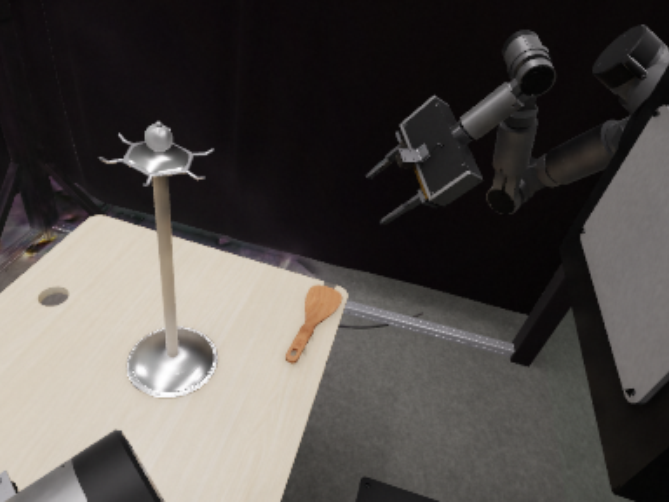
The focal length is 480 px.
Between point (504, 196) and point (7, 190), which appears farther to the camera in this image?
point (7, 190)

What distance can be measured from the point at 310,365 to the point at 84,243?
55.1cm

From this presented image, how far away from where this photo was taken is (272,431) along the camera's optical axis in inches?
29.81

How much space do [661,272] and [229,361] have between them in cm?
68.1

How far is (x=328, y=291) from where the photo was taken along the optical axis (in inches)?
39.94

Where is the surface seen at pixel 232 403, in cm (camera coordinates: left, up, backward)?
(16.7, -25.0, -78.2)

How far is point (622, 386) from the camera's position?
33.8cm

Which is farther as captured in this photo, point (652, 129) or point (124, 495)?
point (652, 129)

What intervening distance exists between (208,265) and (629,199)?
807mm

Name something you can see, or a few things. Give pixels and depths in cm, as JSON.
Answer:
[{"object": "silver metal utensil stand", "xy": [185, 359], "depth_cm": 80.9}, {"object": "brown wooden spatula", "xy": [323, 307], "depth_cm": 97.5}]

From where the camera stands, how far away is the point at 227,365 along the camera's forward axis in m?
0.837

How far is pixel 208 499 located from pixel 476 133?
0.656 meters

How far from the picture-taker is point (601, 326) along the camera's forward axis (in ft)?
1.305

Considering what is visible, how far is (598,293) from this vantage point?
41.2 cm

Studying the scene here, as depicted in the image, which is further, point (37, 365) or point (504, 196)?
point (504, 196)

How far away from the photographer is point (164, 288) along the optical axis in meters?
0.708

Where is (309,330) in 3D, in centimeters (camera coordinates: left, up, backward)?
(4.9, -15.2, -91.8)

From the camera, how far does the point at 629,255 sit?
0.379m
